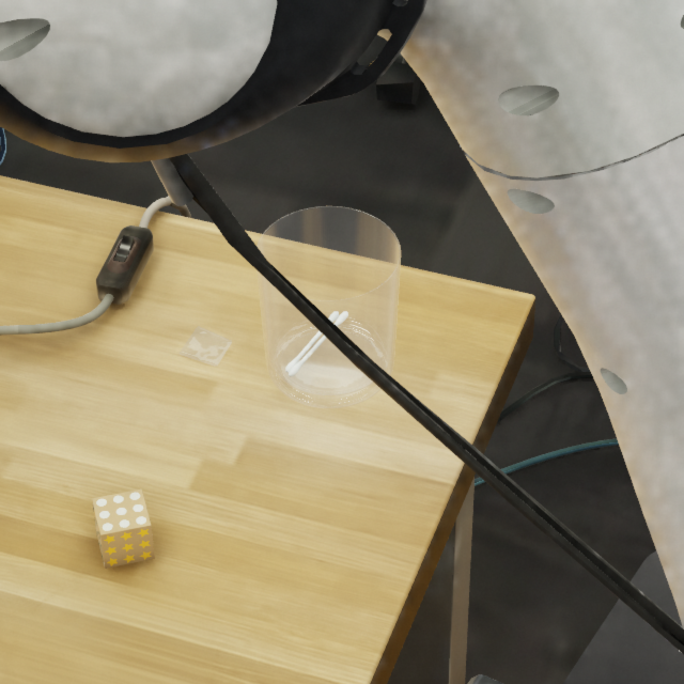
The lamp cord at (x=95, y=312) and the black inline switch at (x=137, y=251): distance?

0.2ft

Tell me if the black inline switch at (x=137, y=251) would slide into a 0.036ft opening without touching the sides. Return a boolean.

false

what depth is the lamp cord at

4.7ft

